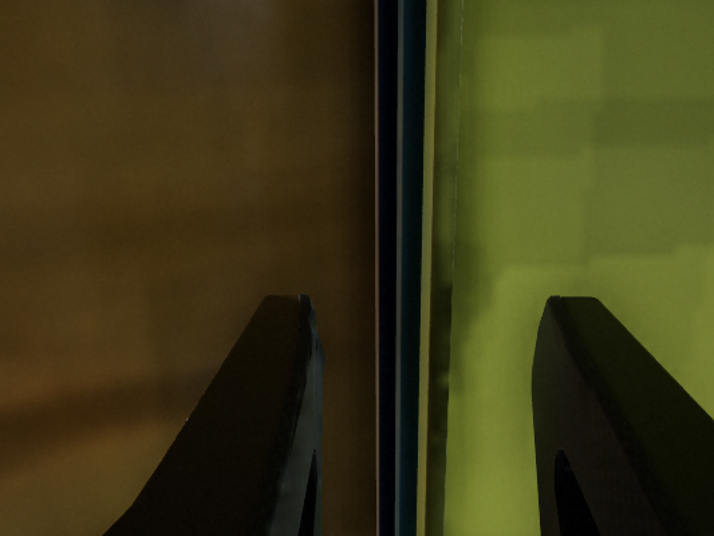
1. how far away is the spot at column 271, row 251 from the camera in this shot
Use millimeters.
115mm
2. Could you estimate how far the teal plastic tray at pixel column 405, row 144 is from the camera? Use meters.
0.089m
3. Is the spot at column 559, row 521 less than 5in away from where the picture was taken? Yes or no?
yes
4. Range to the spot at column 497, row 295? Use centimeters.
10.4cm
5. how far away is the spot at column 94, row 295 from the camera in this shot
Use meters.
0.109m
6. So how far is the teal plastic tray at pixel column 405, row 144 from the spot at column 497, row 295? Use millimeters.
25mm
